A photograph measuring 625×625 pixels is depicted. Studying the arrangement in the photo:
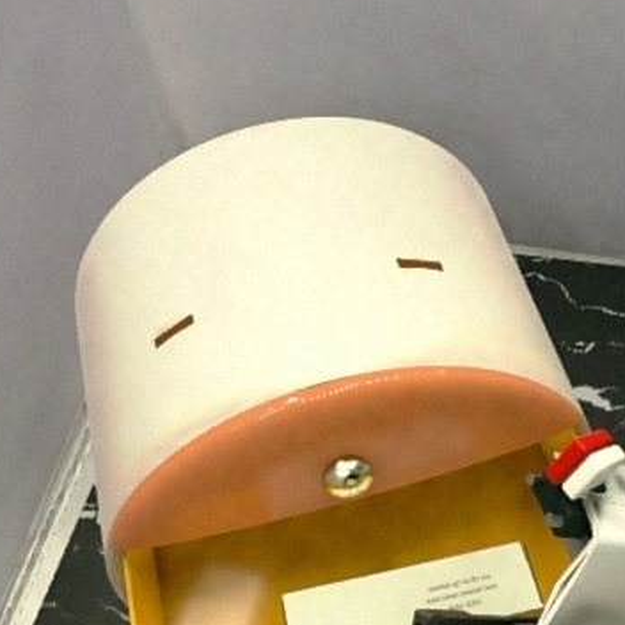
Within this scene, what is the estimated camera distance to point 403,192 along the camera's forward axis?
1.913ft

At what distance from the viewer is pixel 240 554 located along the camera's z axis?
624 mm

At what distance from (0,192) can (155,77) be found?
0.220m

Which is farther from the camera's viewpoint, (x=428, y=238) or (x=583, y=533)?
(x=428, y=238)

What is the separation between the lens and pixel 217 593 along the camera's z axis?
2.011ft

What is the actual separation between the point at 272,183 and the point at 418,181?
7.3 cm

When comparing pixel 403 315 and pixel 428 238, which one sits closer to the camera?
pixel 403 315

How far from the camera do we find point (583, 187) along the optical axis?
811 mm

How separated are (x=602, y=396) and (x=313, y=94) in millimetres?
281

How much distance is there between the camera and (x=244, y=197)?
57.3 cm

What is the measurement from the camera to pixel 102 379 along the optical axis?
1.921ft

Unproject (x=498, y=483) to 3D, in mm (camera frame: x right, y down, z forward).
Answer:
(95, 88, 628)

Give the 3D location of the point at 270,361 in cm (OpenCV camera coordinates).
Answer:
(-1.7, 2.0, 51.3)

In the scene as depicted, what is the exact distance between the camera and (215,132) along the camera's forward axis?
91.0 cm

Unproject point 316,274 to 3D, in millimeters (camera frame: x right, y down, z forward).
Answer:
(2, -17, 537)

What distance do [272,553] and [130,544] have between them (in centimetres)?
10.1

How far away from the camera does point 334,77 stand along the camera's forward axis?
2.671ft

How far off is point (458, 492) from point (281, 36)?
341mm

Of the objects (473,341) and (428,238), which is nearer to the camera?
(473,341)

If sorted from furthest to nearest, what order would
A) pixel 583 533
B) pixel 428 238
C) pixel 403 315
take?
1. pixel 428 238
2. pixel 403 315
3. pixel 583 533

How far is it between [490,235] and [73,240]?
12.71 inches

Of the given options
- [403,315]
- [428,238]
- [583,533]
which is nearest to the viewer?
[583,533]

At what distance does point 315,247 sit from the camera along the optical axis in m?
0.547
